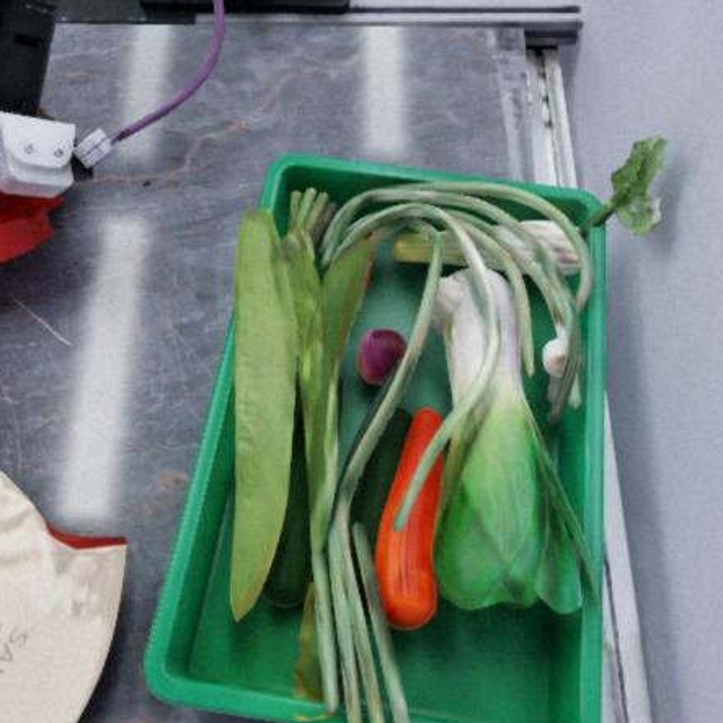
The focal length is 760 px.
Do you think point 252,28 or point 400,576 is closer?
point 400,576

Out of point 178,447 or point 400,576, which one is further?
point 178,447

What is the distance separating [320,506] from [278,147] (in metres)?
0.327

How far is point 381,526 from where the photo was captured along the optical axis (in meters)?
0.474

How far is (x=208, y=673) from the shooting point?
1.538 ft

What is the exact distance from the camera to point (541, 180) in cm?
67.4

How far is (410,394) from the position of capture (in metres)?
0.545

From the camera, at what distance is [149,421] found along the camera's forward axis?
0.535 m

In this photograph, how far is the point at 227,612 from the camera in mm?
483

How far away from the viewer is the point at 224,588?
48.9 cm

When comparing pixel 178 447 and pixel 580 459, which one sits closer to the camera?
pixel 580 459

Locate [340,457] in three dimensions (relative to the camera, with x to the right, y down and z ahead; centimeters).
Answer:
(-1.5, 6.6, 52.5)

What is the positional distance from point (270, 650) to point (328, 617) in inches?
2.70

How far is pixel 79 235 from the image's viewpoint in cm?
59.6

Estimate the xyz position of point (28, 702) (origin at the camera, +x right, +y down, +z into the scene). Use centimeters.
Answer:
(-18.5, 18.9, 42.4)

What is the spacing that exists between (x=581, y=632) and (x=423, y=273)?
278 mm

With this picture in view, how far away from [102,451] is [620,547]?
37.1 cm
